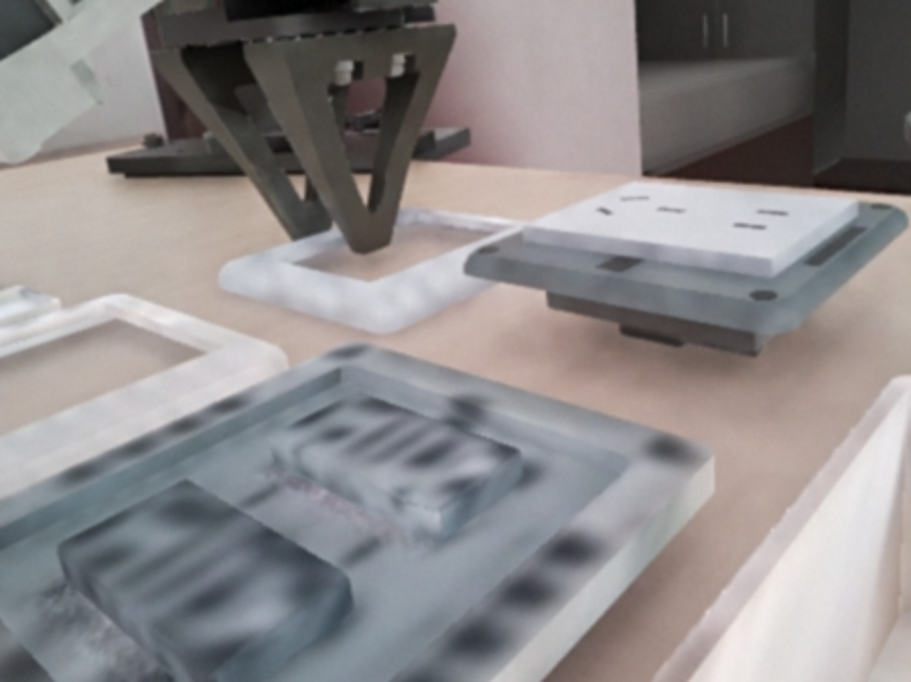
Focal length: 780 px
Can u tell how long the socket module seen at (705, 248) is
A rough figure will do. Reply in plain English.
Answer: Based on the photo, the length of the socket module seen at (705, 248) is estimated at 8 centimeters.
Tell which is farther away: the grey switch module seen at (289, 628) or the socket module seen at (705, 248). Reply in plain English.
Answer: Looking at the grey switch module seen at (289, 628) and the socket module seen at (705, 248), the one further back is the socket module.
